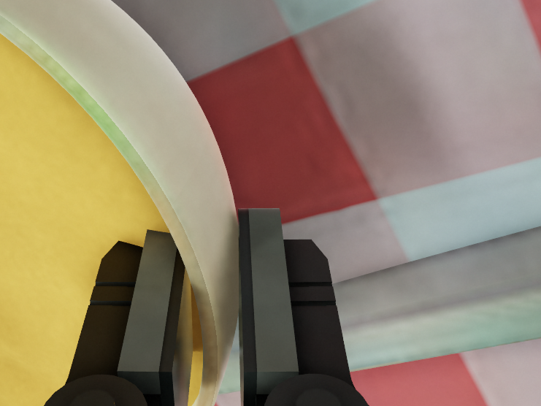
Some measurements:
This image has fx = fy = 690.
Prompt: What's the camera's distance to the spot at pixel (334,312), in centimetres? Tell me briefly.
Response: Along the camera's viewing axis, the spot at pixel (334,312) is 9.8 centimetres out.

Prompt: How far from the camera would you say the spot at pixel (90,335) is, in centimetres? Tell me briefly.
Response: The distance from the camera to the spot at pixel (90,335) is 9.2 centimetres.

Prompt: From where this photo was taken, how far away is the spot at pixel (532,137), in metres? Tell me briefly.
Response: The distance between the lens and the spot at pixel (532,137) is 0.133 metres.

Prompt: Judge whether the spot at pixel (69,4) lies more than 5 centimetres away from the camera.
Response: Yes.

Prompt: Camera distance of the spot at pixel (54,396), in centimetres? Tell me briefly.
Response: The z-distance from the camera to the spot at pixel (54,396) is 7.8 centimetres.

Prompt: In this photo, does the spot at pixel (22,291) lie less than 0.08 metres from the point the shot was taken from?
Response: No.

